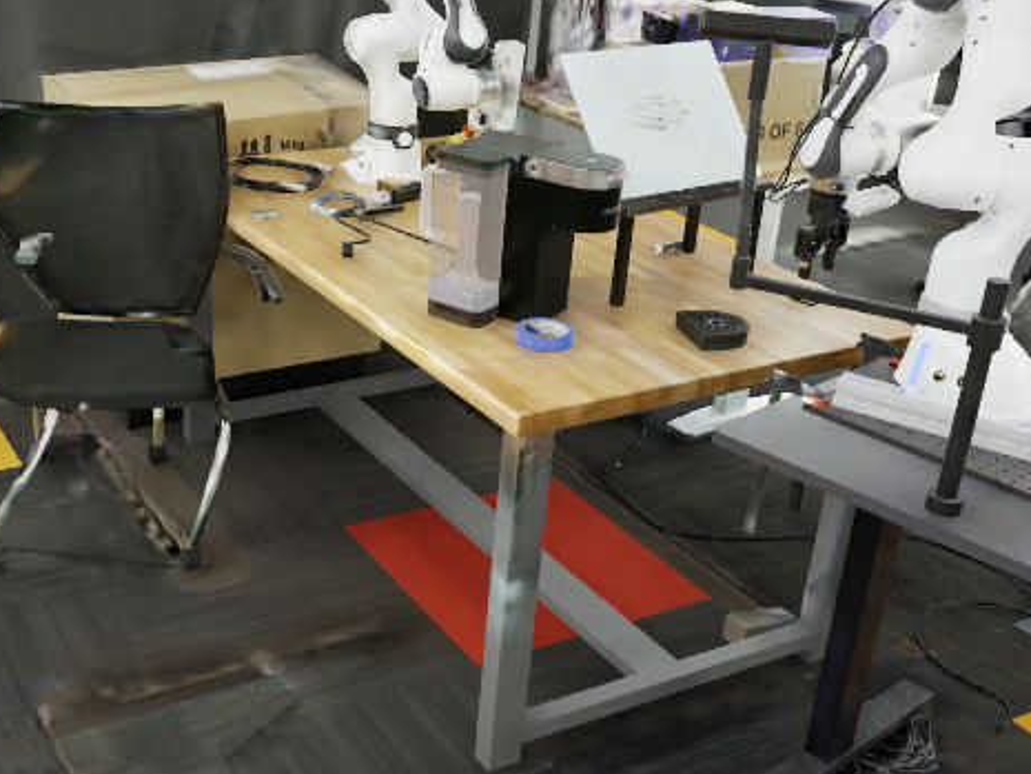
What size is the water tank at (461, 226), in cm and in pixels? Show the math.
True span: about 25.8 cm
Endpoints: (456, 307), (465, 166)
Apparent span = sqrt((465 - 456)^2 + (307 - 166)^2) = 141 px
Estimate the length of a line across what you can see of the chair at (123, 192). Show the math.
True span: about 46.9 cm
Endpoints: (123, 107), (123, 316)
Apparent span = 316 - 107 = 209 px
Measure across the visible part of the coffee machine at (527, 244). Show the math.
True span: about 32.7 cm
Endpoints: (510, 321), (550, 142)
Apparent span = sqrt((550 - 510)^2 + (321 - 142)^2) = 183 px
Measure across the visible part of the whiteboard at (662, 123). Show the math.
True span: about 32.3 cm
Endpoints: (633, 46), (690, 197)
Apparent span = sqrt((690 - 633)^2 + (197 - 46)^2) = 161 px
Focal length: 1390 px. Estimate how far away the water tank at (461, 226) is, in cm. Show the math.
Distance = focal length * true span / apparent span = 1390 * 25.8 / 141 = 254.3 cm
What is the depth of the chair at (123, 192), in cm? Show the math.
Distance = focal length * true span / apparent span = 1390 * 46.9 / 209 = 311.9 cm
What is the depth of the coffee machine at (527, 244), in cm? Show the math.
Distance = focal length * true span / apparent span = 1390 * 32.7 / 183 = 248.4 cm
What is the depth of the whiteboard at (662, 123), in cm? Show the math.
Distance = focal length * true span / apparent span = 1390 * 32.3 / 161 = 278.9 cm
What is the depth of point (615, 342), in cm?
248.2
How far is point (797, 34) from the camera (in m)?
1.817
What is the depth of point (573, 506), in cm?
345.5
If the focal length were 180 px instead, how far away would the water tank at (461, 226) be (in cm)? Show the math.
Distance = focal length * true span / apparent span = 180 * 25.8 / 141 = 32.9 cm
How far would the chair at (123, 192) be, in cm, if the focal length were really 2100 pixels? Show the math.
Distance = focal length * true span / apparent span = 2100 * 46.9 / 209 = 471.2 cm
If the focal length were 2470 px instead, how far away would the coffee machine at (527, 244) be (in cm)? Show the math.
Distance = focal length * true span / apparent span = 2470 * 32.7 / 183 = 441.4 cm
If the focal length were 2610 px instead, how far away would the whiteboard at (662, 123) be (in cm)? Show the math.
Distance = focal length * true span / apparent span = 2610 * 32.3 / 161 = 523.6 cm
